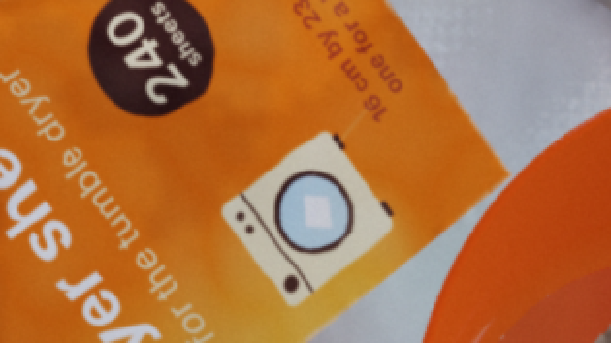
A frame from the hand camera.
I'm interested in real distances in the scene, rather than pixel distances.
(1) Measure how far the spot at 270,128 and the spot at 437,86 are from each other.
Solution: 42 mm
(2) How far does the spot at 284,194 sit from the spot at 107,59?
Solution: 50 mm
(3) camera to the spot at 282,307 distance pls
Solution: 326 mm
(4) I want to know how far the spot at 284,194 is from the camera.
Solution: 330 mm
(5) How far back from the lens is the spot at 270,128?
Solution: 331 mm
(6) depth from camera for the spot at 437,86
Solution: 342 mm
